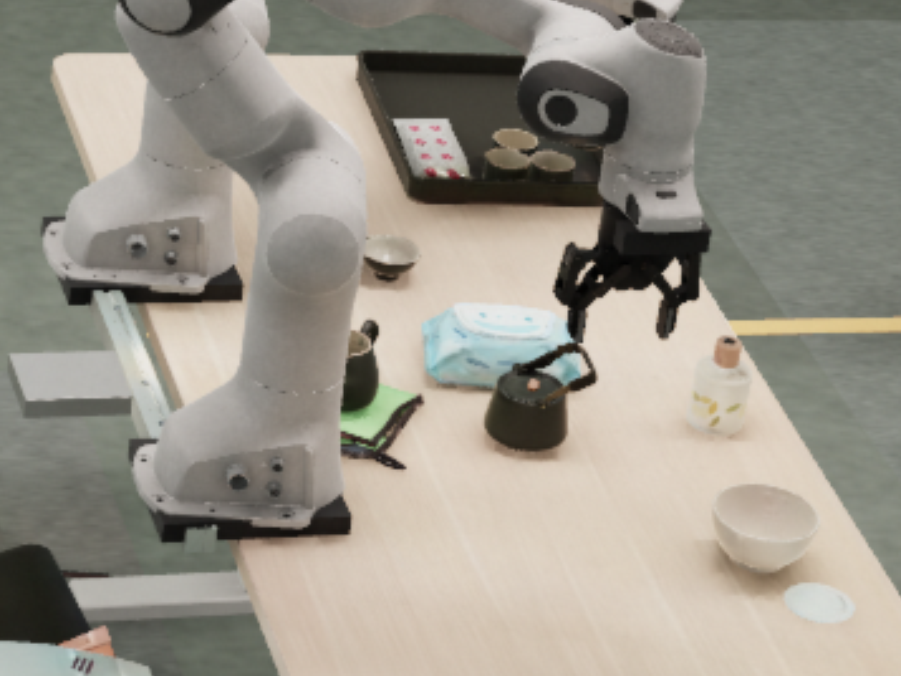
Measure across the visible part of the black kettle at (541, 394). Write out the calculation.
Real size ≈ 8.6 cm
Edge pixels: (502, 373), (567, 409)
Size in pixels = √((567 - 502)² + (409 - 373)²) = 74 px
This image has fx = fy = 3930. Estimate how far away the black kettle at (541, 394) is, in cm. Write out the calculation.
Distance = focal length × real size / size in pixels = 3930 × 8.6 / 74 = 456.7 cm
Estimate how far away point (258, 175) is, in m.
4.02
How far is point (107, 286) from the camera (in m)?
4.48
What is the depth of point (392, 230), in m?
4.76
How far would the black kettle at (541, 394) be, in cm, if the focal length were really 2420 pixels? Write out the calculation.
Distance = focal length × real size / size in pixels = 2420 × 8.6 / 74 = 281.2 cm
